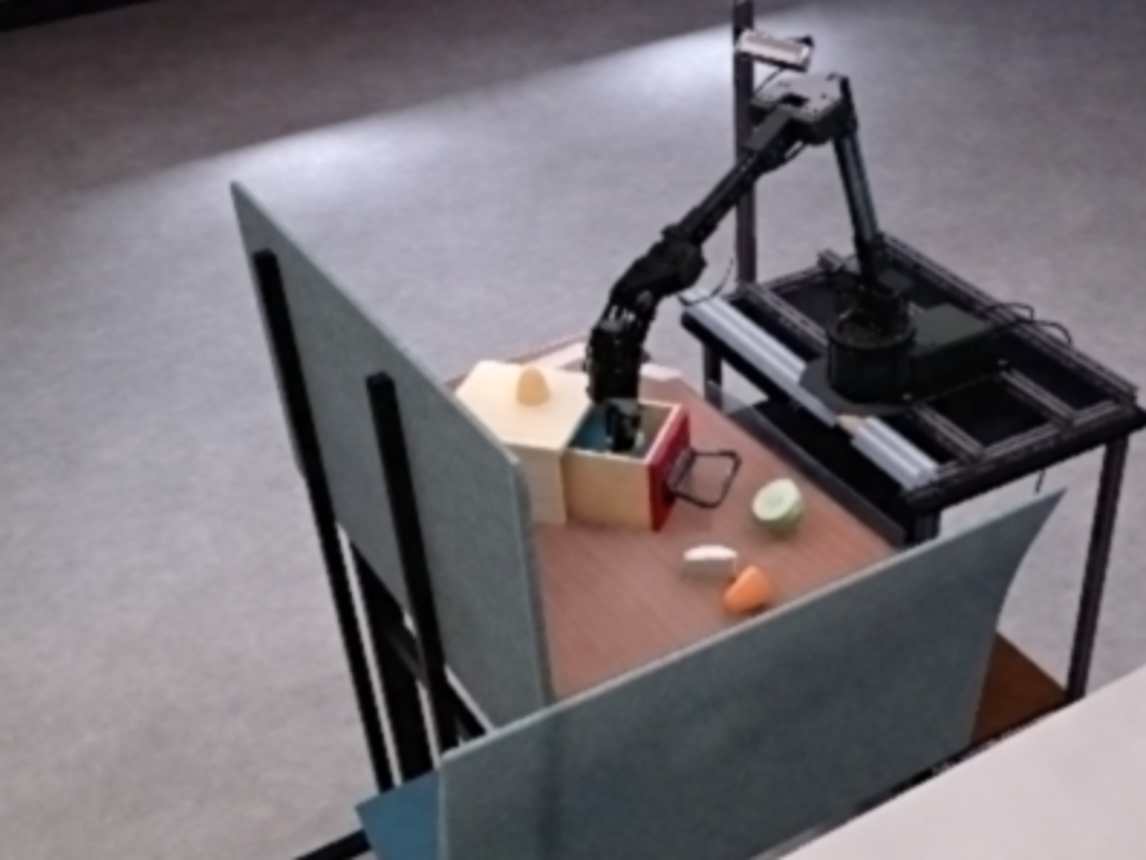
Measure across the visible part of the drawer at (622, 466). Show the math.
True size: about 18.8 cm
Endpoints: (560, 466), (738, 466)
Size in pixels = 738 - 560 = 178 px
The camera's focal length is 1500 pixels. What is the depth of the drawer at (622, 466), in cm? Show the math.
Distance = focal length * true size / size in pixels = 1500 * 18.8 / 178 = 158.4 cm
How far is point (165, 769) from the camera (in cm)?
224.3
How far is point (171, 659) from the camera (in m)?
2.440
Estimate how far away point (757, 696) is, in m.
1.323
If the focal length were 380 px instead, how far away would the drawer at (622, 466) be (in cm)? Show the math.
Distance = focal length * true size / size in pixels = 380 * 18.8 / 178 = 40.1 cm
